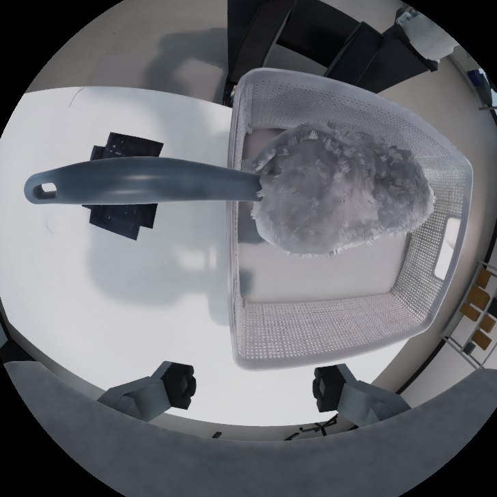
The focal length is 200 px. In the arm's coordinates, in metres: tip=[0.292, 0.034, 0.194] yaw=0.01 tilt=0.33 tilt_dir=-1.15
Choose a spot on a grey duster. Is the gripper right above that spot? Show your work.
Grey duster: pixel (291, 189)
Going straight down, the gripper lands at: (239, 249)
Gap right in the picture ≈ 0.026 m
Gap up in the picture ≈ 0.084 m
Picture right, in the arm's axes = (cos(yaw), sin(yaw)) = (cos(0.01), sin(0.01)) = (1.000, 0.010)
Picture up, in the arm's axes = (-sin(yaw), cos(yaw)) = (-0.010, 1.000)
Move = gap right × picture right + gap up × picture up = 0.026 × (1.000, 0.010) + 0.084 × (-0.010, 1.000) = (0.025, 0.084) m
Target = tip + move = (0.292, 0.034) + (0.025, 0.084) = (0.317, 0.118) m
Distance to move = √(0.025² + 0.084²) = 0.088 m
Lined up (within 0.02 m)? 0.088 ≥ 0.02, so no
